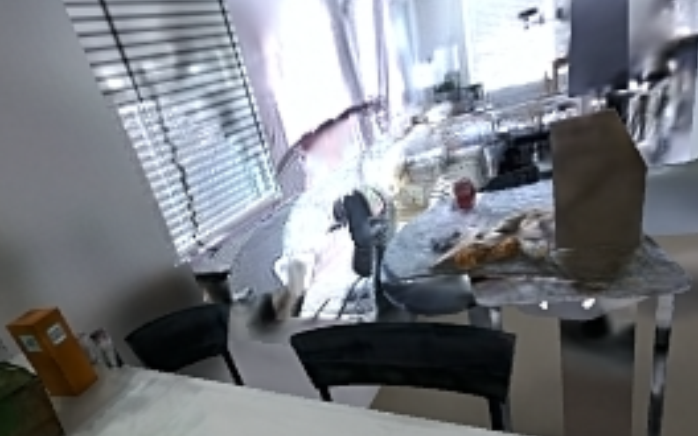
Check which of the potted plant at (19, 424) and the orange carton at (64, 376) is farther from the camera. orange carton
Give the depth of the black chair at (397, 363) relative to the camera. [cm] 85.0
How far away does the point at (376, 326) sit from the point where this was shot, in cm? 84.0
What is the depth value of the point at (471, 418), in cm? 176.6
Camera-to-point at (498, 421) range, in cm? 80.0
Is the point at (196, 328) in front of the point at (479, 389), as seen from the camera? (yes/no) No
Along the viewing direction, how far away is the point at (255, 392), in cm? 76.2
